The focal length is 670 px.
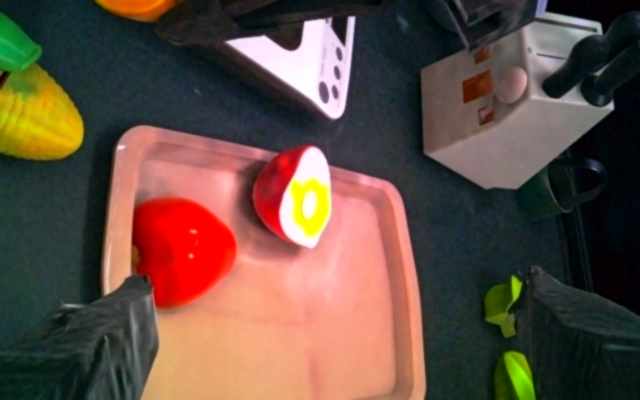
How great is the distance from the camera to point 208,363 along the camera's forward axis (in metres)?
0.323

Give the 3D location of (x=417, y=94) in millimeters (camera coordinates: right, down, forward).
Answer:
(78, -84, 533)

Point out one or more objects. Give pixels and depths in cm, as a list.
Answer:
- black-handled utensil [617,73]: 41.2 cm
- knife [583,52]: 38.7 cm
- dark green cylinder [548,190]: 59.3 cm
- halved toy apple [297,212]: 35.7 cm
- red toy tomato [162,244]: 29.5 cm

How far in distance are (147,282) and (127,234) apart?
0.191 meters

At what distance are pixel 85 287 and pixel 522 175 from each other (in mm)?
366

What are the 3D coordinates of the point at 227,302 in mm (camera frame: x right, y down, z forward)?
(-47, 52, 340)

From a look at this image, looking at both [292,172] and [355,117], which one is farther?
[355,117]

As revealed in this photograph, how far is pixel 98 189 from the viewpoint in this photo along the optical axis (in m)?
0.306

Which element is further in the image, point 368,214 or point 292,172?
point 368,214

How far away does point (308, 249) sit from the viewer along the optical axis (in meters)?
0.393

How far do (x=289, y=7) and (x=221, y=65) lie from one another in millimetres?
146

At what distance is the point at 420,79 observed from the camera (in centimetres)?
54.1

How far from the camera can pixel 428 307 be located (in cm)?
47.1

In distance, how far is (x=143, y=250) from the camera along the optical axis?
0.986 feet

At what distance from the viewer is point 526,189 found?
0.606 meters

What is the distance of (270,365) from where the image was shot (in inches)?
13.80

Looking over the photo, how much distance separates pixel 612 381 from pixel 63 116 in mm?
230
